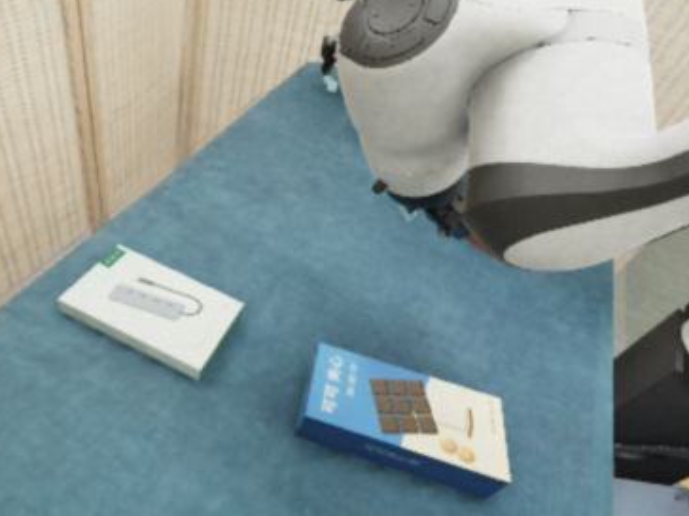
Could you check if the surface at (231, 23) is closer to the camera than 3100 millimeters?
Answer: Yes
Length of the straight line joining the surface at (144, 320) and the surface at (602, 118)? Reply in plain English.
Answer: The actual distance between the surface at (144, 320) and the surface at (602, 118) is close to 469 millimeters.
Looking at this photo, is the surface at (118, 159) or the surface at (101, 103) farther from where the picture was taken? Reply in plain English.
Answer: Of the pair the surface at (118, 159) and the surface at (101, 103), the one farther out is the surface at (118, 159).
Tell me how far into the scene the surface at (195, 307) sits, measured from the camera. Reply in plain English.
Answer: Measured from the camera, the surface at (195, 307) is 573 millimeters away.
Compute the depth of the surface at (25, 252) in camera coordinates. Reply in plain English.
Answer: The picture puts the surface at (25, 252) at a depth of 983 millimeters.
